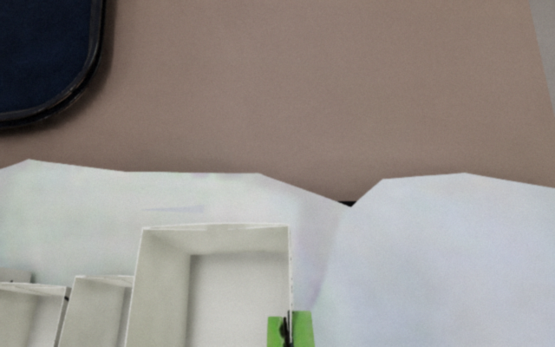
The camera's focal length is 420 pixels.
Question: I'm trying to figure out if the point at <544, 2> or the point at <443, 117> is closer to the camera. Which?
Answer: the point at <443, 117>

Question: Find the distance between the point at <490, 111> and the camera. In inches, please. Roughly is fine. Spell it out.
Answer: eleven inches

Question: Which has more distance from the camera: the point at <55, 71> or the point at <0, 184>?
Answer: the point at <55, 71>

